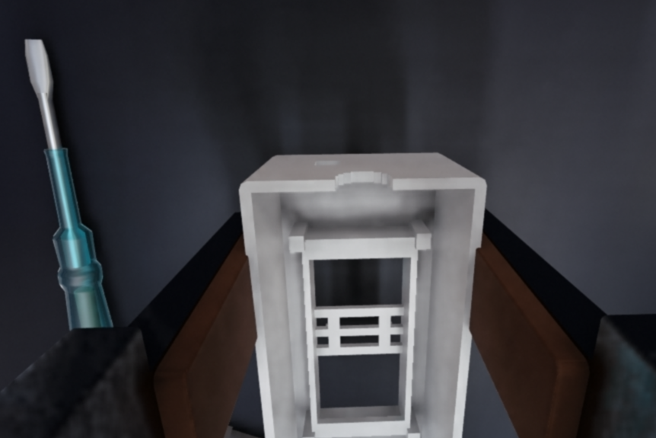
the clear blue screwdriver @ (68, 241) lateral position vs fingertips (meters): 0.08 to the left
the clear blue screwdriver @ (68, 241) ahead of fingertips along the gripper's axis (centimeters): 3
